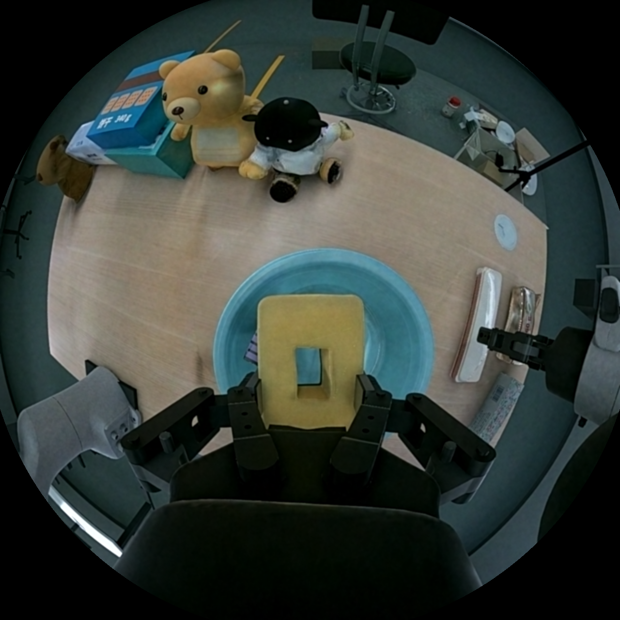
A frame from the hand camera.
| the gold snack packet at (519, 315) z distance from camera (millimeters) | 266 |
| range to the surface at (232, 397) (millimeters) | 98 |
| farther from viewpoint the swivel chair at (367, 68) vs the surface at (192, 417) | swivel chair at (367, 68) |
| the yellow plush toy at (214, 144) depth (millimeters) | 196 |
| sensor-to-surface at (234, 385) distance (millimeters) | 229 |
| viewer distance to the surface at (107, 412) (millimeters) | 252 |
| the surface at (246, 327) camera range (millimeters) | 250 |
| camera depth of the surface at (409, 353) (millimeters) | 239 |
